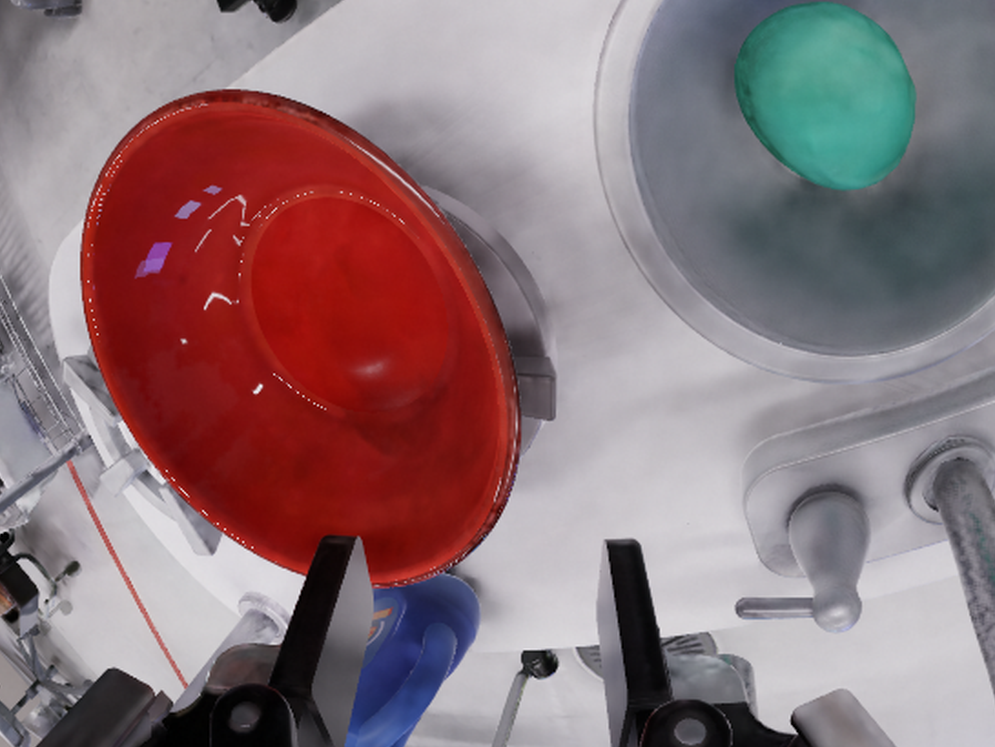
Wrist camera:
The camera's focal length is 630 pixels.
Q: left or right for the toy tap knob seen at (841, 552)
A: Right
Q: In this picture, the green ball is left of the gripper or right?
A: Right
Q: Tell me how to nudge the arm so it's aiming right at the spot at pixel (841, 217). Measure in inches.
A: 5.3 inches right, then 1.5 inches up
Q: how much do we shift the wrist sideways to center the fingers on the red bowl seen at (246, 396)
Measure in inches.
A: 3.8 inches left
Q: How far to the left or right of where the gripper is pointing is the spot at pixel (412, 441) (inches)?
A: 1.2 inches left
Q: What's the approach distance from the fingertips to the green ball (inches)?
A: Roughly 3.7 inches
Q: teleop check: sideways distance from claw to the spot at pixel (879, 279) (inches)?
A: 5.7 inches right
